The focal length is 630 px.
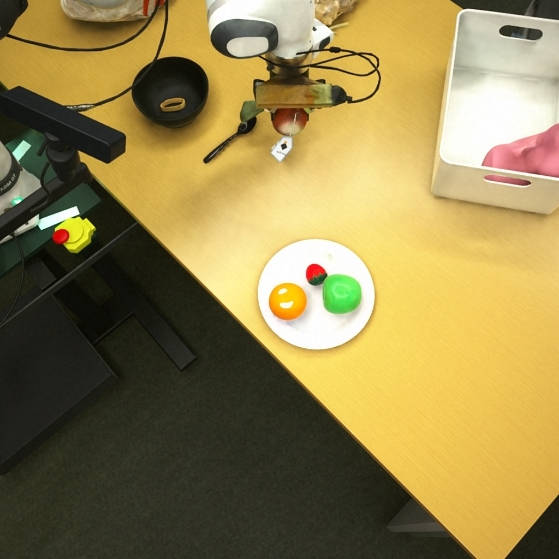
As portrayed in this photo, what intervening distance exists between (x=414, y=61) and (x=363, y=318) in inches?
25.35

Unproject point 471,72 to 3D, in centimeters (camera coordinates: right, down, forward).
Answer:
(43.6, -46.9, 143.1)

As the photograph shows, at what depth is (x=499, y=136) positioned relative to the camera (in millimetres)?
1364

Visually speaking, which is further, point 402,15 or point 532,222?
point 402,15

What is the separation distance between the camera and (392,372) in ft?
3.888

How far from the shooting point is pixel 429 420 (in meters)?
1.149

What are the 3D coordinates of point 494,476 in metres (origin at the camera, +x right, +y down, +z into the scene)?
(0.377, 0.347, 1.107)

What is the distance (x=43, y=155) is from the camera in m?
1.496

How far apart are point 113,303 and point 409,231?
130.4 centimetres

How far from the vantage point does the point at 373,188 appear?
133.3 centimetres

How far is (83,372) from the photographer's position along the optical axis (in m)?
2.067

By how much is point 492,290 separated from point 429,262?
0.132 m

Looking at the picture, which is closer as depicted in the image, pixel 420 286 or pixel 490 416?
pixel 490 416

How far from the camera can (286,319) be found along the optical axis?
1.196m

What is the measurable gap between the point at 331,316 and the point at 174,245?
356 millimetres

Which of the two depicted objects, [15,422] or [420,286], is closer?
[420,286]

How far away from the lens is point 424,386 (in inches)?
46.14
